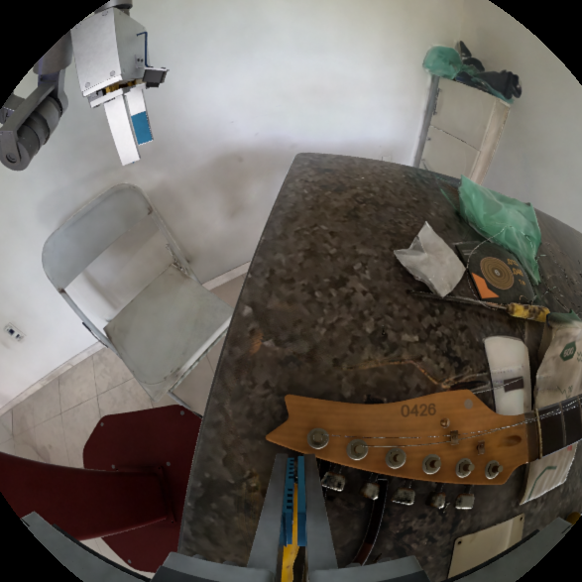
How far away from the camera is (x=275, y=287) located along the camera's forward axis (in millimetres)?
255

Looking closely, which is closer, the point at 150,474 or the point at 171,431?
the point at 150,474

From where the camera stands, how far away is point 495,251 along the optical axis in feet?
0.870

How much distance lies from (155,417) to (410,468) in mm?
692

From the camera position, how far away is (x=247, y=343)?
21.7 cm

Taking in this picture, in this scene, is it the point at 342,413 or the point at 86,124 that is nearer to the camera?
the point at 342,413

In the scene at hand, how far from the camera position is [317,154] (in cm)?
47.9

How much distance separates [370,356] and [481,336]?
0.447ft

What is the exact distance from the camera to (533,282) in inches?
9.43

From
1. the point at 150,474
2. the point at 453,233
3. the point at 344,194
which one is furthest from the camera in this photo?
the point at 150,474

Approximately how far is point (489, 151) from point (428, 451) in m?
1.687

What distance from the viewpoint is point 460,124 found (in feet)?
2.960

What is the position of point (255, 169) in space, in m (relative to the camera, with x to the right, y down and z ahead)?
(-0.148, -0.498, 0.909)

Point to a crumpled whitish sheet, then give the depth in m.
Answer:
(442, 264), 0.247 m

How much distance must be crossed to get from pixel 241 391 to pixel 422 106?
1692 mm

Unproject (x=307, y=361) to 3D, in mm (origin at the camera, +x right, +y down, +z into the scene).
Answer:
(14, 61, 204)

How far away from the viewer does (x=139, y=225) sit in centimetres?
79.0

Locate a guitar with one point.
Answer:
(383, 444)

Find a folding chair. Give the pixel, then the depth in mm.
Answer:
(183,331), 612 mm

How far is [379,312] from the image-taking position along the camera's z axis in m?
0.231

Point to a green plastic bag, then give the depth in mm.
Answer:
(492,203), 281 mm
